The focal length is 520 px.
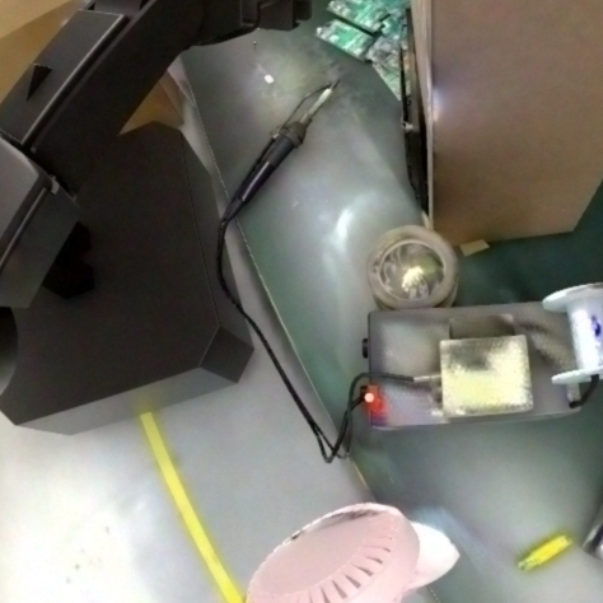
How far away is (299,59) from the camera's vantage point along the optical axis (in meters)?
0.596

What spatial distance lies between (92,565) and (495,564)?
3.712ft

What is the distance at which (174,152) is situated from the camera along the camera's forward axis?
112.5 centimetres

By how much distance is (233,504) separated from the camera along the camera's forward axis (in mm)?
1125

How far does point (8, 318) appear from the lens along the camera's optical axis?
31.7cm

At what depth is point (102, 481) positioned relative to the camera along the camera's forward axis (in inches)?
47.60

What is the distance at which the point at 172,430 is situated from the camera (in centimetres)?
120.5

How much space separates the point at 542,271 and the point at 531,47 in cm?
27.9

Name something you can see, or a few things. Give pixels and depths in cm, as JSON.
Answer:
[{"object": "pink fan", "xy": [337, 599], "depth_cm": 26.9}]

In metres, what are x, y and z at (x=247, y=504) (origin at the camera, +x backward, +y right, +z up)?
(-1.118, -0.140, -0.458)

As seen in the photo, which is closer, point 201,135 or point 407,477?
point 407,477

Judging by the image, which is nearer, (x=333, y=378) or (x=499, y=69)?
(x=499, y=69)

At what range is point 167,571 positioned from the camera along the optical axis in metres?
1.113

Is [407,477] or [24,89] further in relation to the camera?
[407,477]

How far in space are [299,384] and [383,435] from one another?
725 millimetres

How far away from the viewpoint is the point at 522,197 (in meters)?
0.386

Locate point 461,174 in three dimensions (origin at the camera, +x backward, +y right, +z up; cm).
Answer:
(-35.1, 11.5, 9.1)

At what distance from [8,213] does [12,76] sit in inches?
45.56
